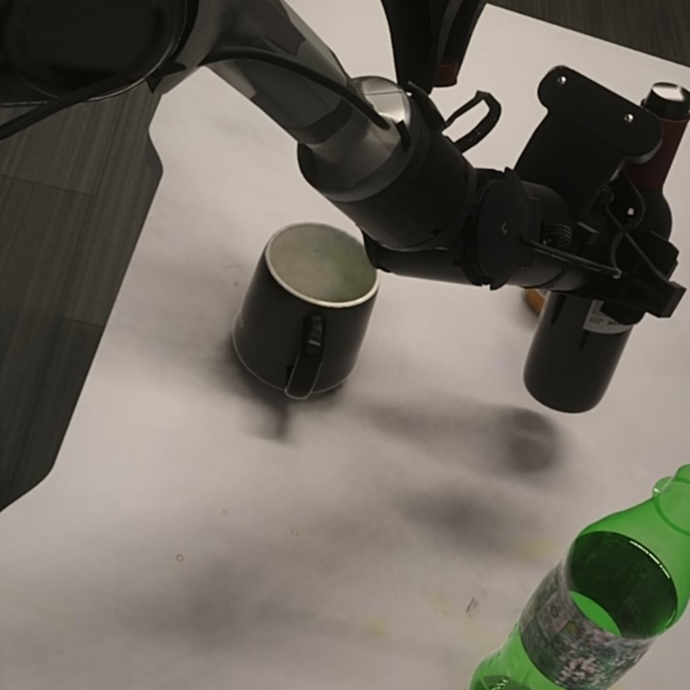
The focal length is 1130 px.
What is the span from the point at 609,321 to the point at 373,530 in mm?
206

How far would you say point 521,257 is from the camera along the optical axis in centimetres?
56.4

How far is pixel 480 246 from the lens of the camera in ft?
1.726

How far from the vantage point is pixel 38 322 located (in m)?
1.767

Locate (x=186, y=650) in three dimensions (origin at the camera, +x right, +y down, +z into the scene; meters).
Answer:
(-0.091, 0.176, 0.653)

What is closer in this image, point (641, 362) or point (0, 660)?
point (0, 660)

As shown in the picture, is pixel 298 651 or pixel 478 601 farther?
pixel 478 601

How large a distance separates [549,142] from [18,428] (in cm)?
117.6

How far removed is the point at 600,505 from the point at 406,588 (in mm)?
176

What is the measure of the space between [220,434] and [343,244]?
0.161m

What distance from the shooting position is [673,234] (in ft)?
3.508

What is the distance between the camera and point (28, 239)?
1.881 m

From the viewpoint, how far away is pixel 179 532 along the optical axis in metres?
0.704

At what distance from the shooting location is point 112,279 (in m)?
1.872

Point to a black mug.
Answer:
[310,266]

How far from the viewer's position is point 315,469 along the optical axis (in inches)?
30.17

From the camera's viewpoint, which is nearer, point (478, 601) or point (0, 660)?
point (0, 660)

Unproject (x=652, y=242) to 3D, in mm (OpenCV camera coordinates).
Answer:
(180, -60, 665)
